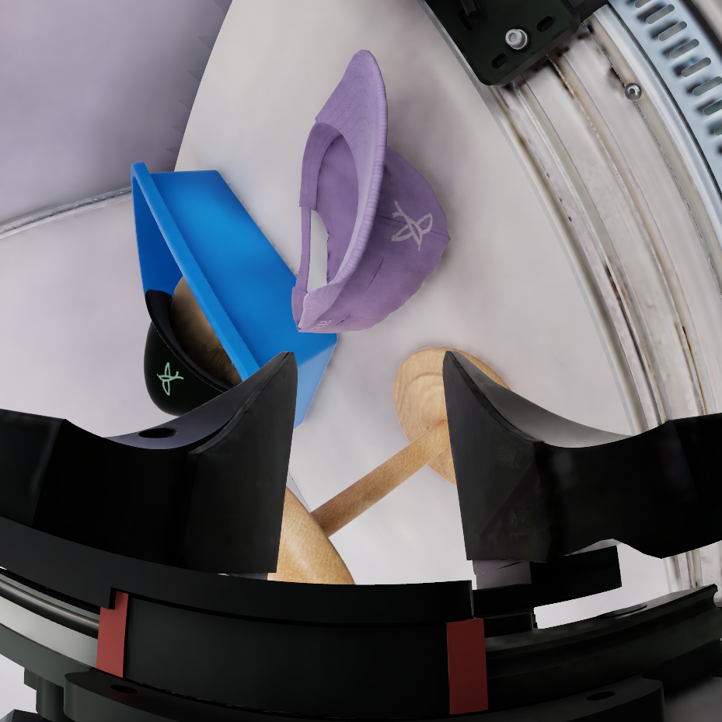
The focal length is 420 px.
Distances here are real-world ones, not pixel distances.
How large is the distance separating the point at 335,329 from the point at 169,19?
0.50 meters

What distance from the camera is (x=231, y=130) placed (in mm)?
476

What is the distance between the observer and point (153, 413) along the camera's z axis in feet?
2.47

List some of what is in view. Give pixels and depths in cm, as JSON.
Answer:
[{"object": "purple hat", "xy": [354, 202], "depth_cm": 34.7}]

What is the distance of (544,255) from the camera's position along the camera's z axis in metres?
0.24

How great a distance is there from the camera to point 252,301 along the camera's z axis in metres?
0.43

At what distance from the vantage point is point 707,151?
0.438 ft

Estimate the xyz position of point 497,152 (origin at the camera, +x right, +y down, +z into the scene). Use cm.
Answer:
(8.5, -13.0, 22.9)

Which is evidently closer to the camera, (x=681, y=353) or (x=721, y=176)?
(x=721, y=176)

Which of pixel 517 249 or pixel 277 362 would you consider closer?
pixel 277 362

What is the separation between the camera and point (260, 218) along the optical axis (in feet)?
1.64

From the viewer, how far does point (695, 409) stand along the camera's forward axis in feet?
0.64

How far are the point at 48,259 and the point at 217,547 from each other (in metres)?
0.89

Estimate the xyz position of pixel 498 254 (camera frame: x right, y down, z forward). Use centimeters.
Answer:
(9.3, -7.1, 26.4)

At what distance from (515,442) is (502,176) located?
0.22 m

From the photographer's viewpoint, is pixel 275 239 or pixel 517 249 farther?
pixel 275 239

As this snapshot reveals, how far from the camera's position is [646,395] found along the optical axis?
21.9 cm

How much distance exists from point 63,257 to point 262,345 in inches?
24.56
